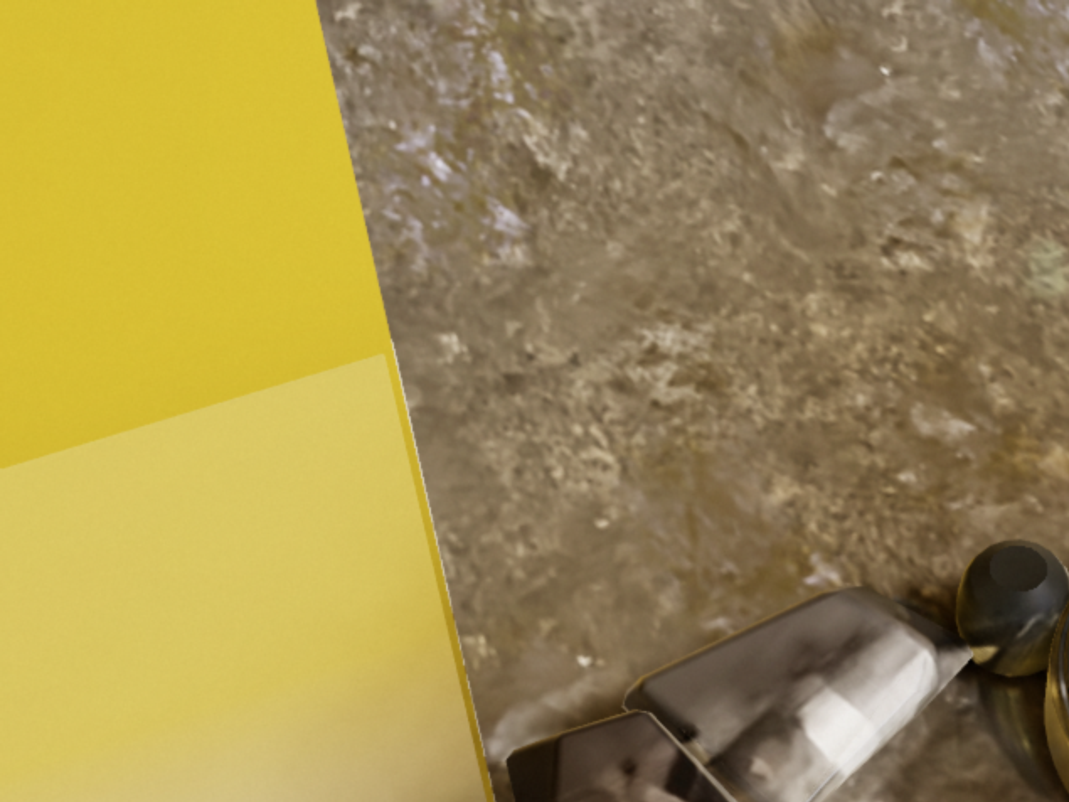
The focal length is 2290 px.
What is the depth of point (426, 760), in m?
1.01
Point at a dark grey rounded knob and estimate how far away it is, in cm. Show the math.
Pixel: (1031, 604)
Edges: (988, 670), (1032, 542)
Span in pixels = sqrt((1032 - 988)^2 + (670 - 542)^2) = 135 px
Actual span: about 7.6 cm
Depth = focal length * actual span / span in pixels = 2290 * 7.6 / 135 = 128.9 cm
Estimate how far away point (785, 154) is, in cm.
155.6
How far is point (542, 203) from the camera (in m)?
1.52
